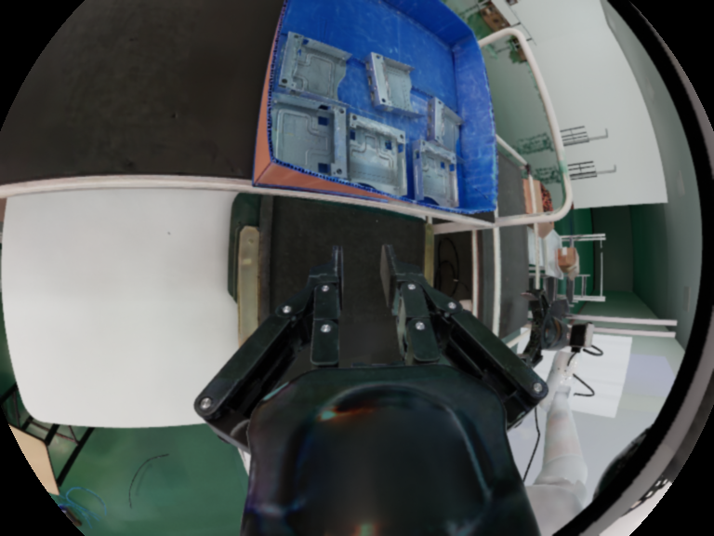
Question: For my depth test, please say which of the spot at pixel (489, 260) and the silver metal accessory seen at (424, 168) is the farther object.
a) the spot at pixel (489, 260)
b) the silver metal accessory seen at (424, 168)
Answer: a

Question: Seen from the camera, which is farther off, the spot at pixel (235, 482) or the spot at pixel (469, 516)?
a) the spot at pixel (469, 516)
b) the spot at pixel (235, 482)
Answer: b

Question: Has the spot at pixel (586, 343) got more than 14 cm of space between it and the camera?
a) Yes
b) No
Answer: a

